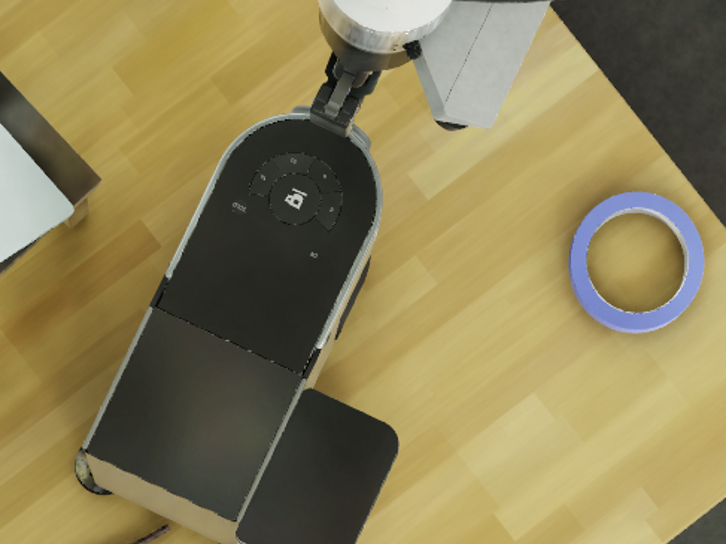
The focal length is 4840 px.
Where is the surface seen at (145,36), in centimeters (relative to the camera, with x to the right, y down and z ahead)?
(-16.3, -17.6, 361.0)

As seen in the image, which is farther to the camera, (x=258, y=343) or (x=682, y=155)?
(x=682, y=155)

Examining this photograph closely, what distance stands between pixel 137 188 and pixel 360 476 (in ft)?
1.369

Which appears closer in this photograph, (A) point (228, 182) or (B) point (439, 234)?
(A) point (228, 182)

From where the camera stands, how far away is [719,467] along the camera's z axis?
3.585 m

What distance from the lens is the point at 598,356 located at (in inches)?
141.43

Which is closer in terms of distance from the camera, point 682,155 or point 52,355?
point 52,355

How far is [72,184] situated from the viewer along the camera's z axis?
3.399 m

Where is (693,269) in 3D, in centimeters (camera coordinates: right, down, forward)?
(24.5, -0.2, 357.9)

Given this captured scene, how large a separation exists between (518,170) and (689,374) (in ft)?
0.651

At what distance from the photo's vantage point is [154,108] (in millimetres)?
3604

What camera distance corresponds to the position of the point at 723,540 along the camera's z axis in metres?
4.286

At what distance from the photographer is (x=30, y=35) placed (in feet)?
11.835

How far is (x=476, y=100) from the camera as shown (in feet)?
10.167

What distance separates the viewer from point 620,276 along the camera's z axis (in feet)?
11.811

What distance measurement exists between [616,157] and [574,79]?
66mm

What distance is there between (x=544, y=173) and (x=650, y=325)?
0.463 feet
